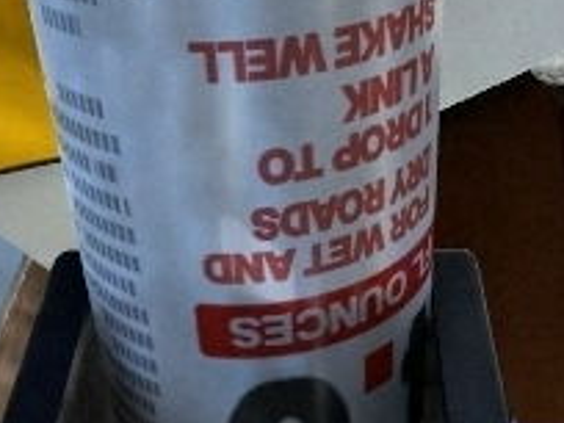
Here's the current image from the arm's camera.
How far away does the point at (355, 255) sit from the point where this was shot? No need to be exact.
8 centimetres
Estimate the real-world distance between the point at (518, 189) and the point at (222, 175). No need to be exact.
108 centimetres
Does the point at (518, 189) lie farther from the camera than the point at (214, 330)? (Y/N)
Y
How far does the point at (258, 291) lie from the point of view of this shot? No need to be exact.
8 centimetres
What depth would a depth sensor at the camera report for the point at (95, 20)? No need to be exact.
7 centimetres
What depth does the camera see the point at (222, 175) at? No need to be exact.
8 centimetres
